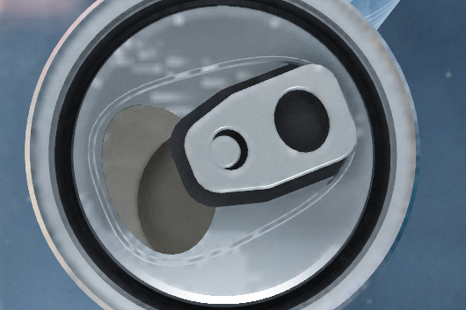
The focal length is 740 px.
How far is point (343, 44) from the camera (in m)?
0.103
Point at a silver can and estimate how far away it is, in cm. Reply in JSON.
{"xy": [187, 219], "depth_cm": 21.8}
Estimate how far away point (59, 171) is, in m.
0.100
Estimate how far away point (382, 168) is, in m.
0.103
